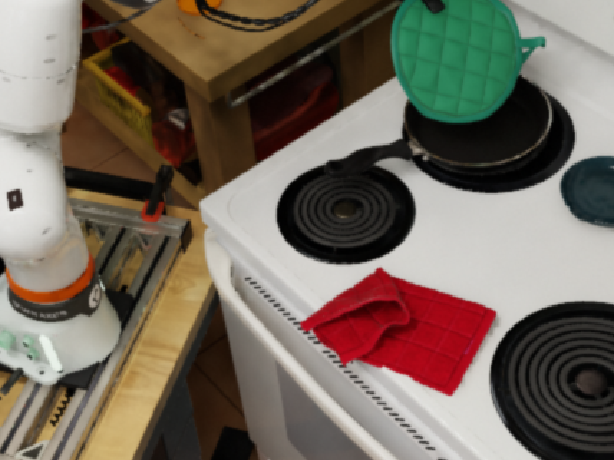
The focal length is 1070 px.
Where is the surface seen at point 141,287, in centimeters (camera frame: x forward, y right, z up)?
(163.4, -25.3, -8.8)

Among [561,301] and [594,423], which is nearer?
[594,423]

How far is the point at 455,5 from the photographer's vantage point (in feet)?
4.88

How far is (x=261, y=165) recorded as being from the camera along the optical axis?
1584 mm

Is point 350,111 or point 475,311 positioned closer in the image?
point 475,311

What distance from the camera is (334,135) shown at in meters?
1.62

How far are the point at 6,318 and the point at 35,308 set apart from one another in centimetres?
8.2

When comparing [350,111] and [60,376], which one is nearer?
[60,376]

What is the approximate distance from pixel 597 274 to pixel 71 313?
69.4 centimetres

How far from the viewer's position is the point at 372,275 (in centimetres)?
140.9

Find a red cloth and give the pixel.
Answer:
(425, 347)

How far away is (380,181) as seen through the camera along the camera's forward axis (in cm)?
156.4

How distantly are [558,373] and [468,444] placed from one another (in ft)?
0.56

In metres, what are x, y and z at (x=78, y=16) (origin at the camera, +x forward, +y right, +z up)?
(1.141, -0.247, 0.231)

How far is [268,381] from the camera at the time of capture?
1.74 meters

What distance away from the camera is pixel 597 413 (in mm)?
1269

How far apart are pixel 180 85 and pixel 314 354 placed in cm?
92.3

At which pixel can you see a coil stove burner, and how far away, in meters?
(588, 377), 1.303 meters

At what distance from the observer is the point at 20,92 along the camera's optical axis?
1156mm
